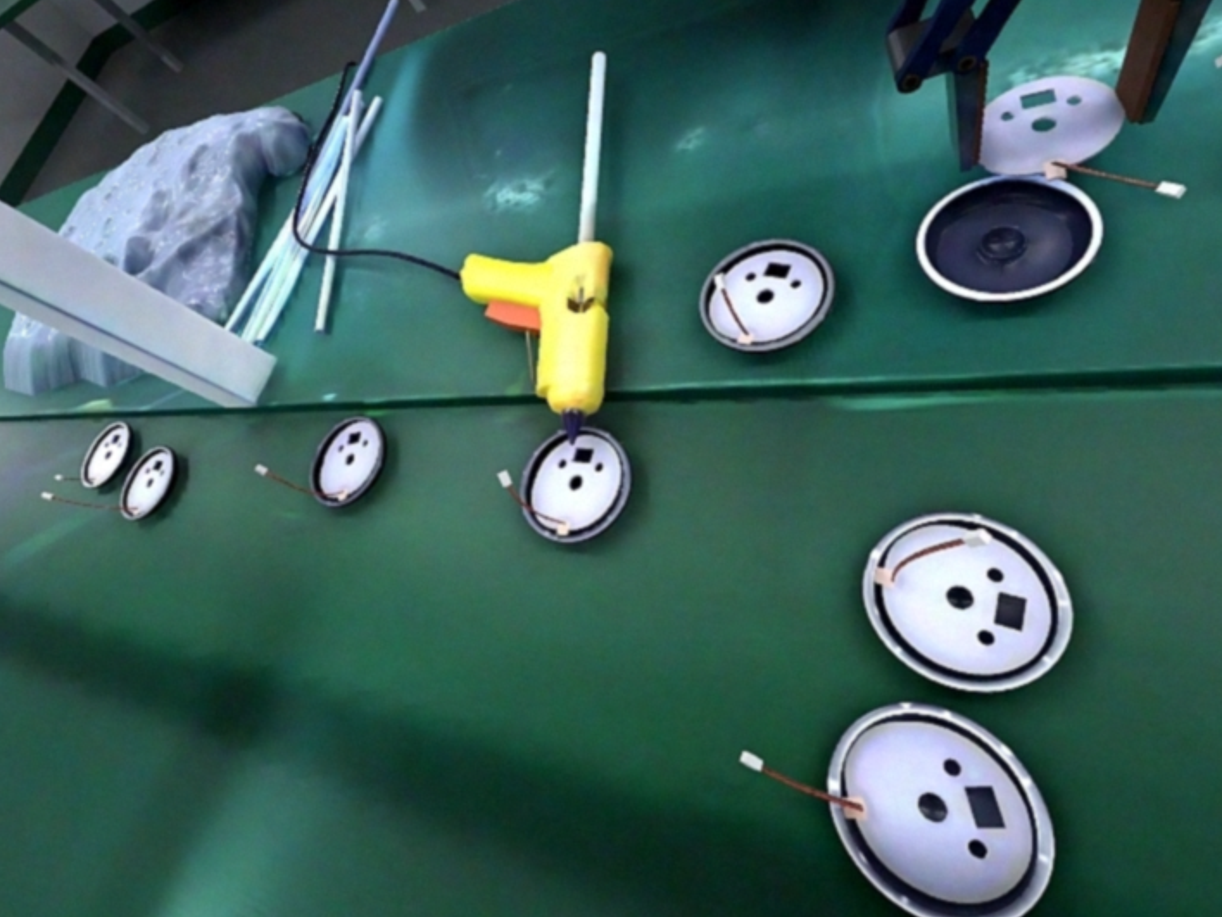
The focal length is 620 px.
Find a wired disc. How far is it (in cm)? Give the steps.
Position in the image: (894, 790)
Opposite edges: (864, 838), (945, 728)
Apparent size = √((945 − 864)² + (838 − 728)²) = 137 px
Actual size ≈ 4.9 cm
Distance from the camera = focal length × actual size ÷ apparent size = 620 × 4.9 ÷ 137 = 22.2 cm
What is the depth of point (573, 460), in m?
0.357
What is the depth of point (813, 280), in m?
0.310
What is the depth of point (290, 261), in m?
0.566
